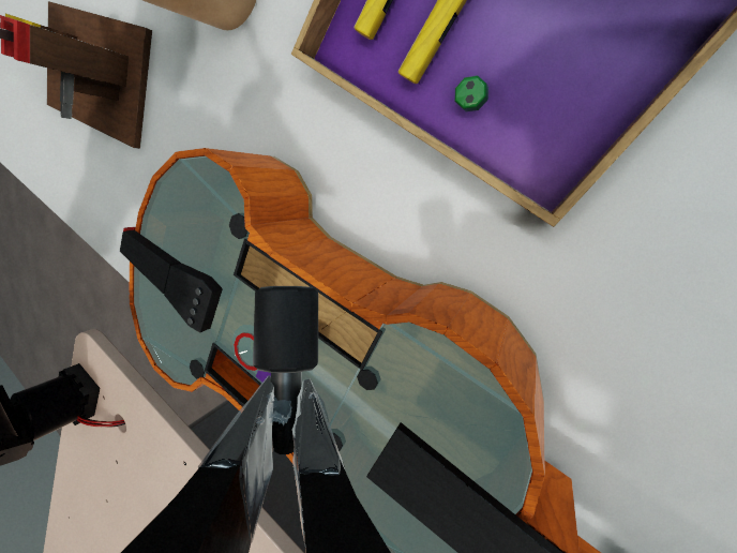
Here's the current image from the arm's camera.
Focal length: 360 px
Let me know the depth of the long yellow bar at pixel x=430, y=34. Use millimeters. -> The long yellow bar at pixel x=430, y=34 has a depth from the camera of 165 millimetres.
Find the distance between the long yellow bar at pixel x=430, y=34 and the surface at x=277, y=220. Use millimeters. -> The estimated distance from the surface at x=277, y=220 to the long yellow bar at pixel x=430, y=34 is 120 millimetres.
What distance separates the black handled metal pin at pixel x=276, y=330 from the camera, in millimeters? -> Along the camera's viewing axis, the black handled metal pin at pixel x=276, y=330 is 89 millimetres out.
